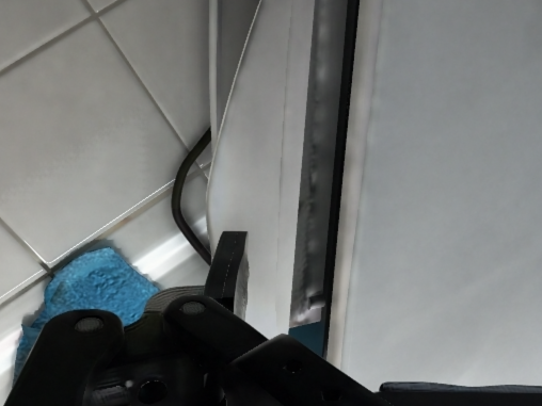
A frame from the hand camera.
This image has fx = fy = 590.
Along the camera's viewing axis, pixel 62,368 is 4 inches out.
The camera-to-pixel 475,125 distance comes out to 8 inches.
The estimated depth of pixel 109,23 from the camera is 13 inches.
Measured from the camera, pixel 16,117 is 13 inches away.
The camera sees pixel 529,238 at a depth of 9 inches.
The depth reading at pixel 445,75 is 7 inches.
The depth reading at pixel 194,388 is 5 inches.
